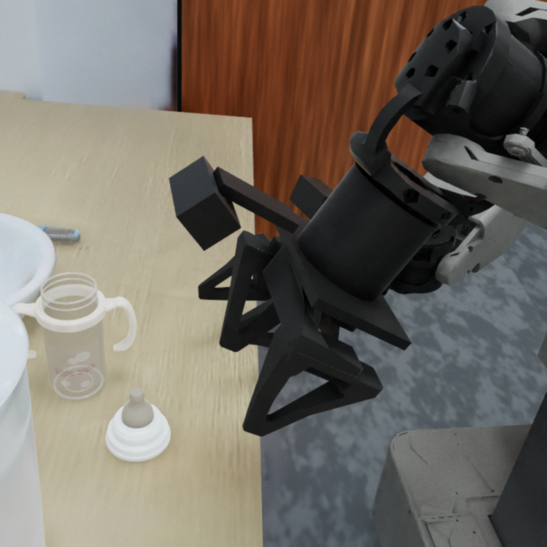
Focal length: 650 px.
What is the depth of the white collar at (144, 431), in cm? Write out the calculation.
True size ≈ 5.1 cm
Opposite edges: (105, 435), (170, 430)
Size in the image = √((170 − 105)² + (435 − 430)²) = 65 px
Distance from the camera = focal length × true size ÷ size in the image = 650 × 5.1 ÷ 65 = 51.0 cm
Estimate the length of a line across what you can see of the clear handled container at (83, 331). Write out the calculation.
True size ≈ 10.1 cm
Opposite edges: (55, 275), (106, 377)
Size in the image = √((106 − 55)² + (377 − 275)²) = 114 px
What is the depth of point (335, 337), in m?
0.58
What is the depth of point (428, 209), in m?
0.33
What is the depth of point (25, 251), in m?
0.67
